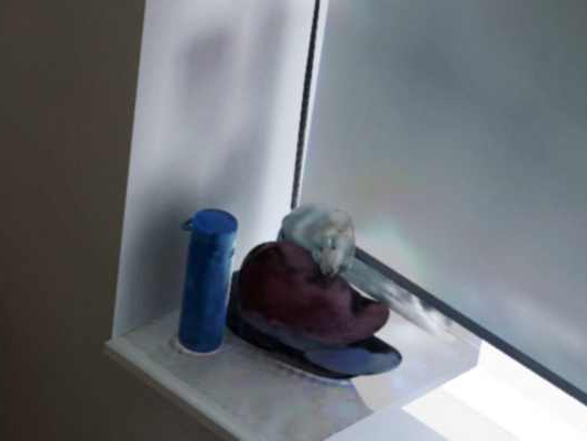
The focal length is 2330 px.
Q1. how far away is the blue cylindrical container at [213, 290] from the camera in this shot
In m, please.
A1. 3.47

Q2. If you measured straight from the surface at [119, 376] to the blue cylindrical container at [213, 290] with a ruler, what would you get? In m, please.
A2. 0.22

Q3. How far away from the viewer does the surface at [12, 122] sit? In m, please.
A3. 3.53

Q4. I want to know how far the surface at [46, 116] is from the camera. In m, please.
A4. 3.47

Q5. Distance of the surface at [119, 376] from the lens? In m, please.
A5. 3.55

Q6. What is the depth value of the surface at [82, 36]? In m, please.
A6. 3.35

Q7. What's the z-distance of the surface at [303, 315] from the camera? In m, please.
A7. 3.45

